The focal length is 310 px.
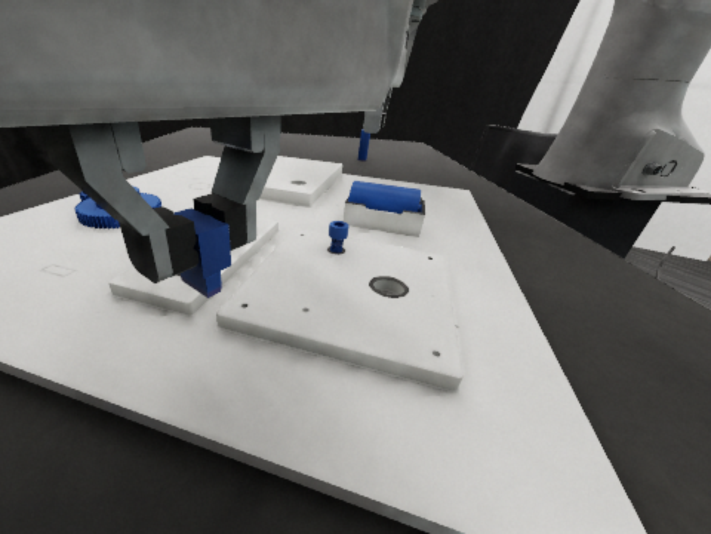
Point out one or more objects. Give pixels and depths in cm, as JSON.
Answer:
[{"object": "large blue cylinder", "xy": [396, 202], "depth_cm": 26.0}]

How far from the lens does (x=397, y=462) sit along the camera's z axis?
10.3cm

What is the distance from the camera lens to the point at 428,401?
12.6 cm

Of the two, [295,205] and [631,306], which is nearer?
[631,306]

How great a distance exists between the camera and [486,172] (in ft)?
5.138

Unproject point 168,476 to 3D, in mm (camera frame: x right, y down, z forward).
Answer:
(-62, 69, 92)

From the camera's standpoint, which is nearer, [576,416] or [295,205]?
[576,416]

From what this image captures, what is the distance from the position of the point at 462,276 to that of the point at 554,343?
0.197 ft

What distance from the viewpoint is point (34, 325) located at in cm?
12.0

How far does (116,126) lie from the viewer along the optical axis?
0.060 meters

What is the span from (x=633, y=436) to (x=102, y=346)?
223 millimetres

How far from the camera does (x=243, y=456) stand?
0.096m

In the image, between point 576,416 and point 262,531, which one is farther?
point 576,416

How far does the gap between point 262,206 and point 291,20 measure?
21.7cm

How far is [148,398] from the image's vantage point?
0.103 m

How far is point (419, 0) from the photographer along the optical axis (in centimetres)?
30.5

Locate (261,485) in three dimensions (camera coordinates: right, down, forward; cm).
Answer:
(-3.2, 7.1, 9.6)

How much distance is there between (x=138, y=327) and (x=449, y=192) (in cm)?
36.6
